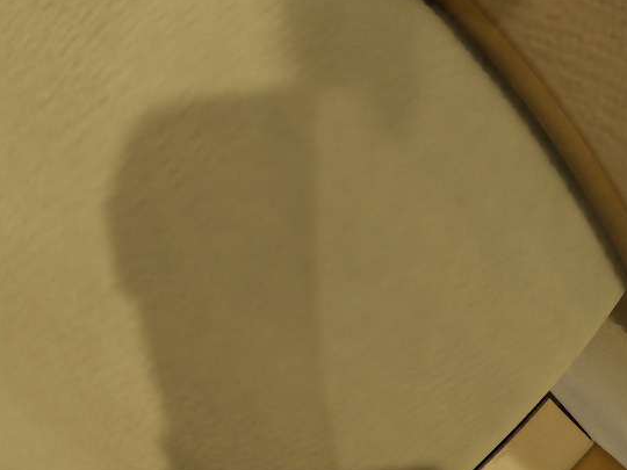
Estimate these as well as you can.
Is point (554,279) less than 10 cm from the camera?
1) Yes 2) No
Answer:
1
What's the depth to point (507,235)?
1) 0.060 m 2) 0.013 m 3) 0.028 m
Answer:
1
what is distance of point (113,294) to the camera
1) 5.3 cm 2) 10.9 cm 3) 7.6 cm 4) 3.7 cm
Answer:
1
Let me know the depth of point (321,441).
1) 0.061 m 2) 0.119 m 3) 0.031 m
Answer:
1
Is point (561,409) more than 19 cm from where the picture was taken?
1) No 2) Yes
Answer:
2
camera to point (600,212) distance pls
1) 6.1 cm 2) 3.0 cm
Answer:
1
